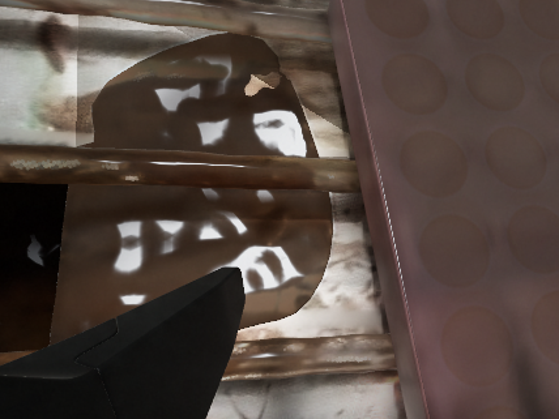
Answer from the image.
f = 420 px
Estimate the distance between the camera and the point at (225, 353).
9.8 centimeters.
Estimate the distance between the camera and the point at (28, 13).
25.4 centimeters.
Estimate the distance between the camera and the point at (52, 93).
24.7 centimeters.
Estimate the distance between the camera and the point at (269, 200).
22.9 centimeters.
Estimate the distance between the camera and the point at (527, 393).
13.9 centimeters.
Estimate the distance between the camera and the point at (203, 34).
25.3 centimeters.
Please tell me the depth of the point at (85, 402) as seen from the camera.
6.0 centimeters.
What's the 3D distance the point at (527, 393) to the point at (85, 402)?
15.0 centimeters.
